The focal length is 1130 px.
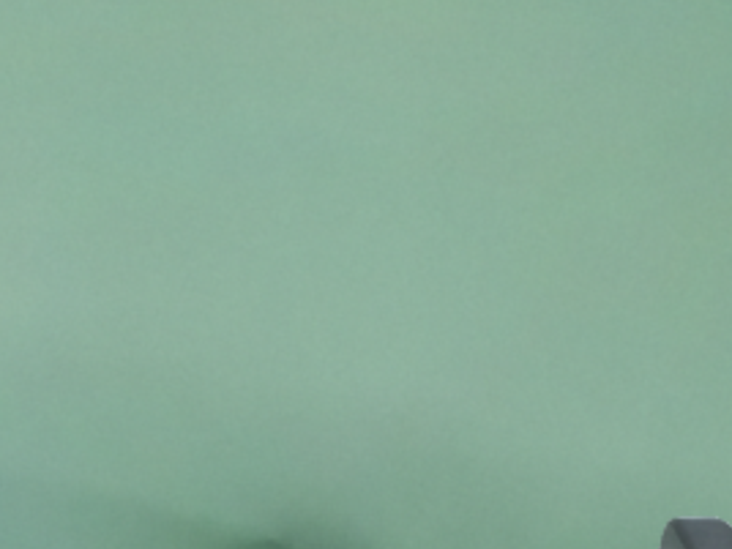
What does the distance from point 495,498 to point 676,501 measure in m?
0.032

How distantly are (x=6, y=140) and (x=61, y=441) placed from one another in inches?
2.17

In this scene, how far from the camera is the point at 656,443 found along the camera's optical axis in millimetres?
203

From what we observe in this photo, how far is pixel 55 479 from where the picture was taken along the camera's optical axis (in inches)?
7.66

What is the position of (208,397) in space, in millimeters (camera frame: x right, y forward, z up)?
(-28, 198, -22)

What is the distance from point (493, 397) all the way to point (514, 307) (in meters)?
0.017

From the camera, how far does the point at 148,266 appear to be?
0.658 ft

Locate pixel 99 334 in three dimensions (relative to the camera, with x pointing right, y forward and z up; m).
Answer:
(-0.047, 0.198, -0.011)

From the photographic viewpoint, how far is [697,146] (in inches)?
8.29

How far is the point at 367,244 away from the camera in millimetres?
204

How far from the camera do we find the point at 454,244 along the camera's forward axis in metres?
0.205

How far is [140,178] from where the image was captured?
0.203 meters

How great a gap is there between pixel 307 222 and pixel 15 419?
62 millimetres

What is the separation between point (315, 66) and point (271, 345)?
52 millimetres

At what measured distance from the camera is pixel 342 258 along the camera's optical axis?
203 mm

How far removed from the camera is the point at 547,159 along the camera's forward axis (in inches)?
8.20

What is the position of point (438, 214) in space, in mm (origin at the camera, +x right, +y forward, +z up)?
(13, 205, 11)

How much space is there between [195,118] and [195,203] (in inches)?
0.62
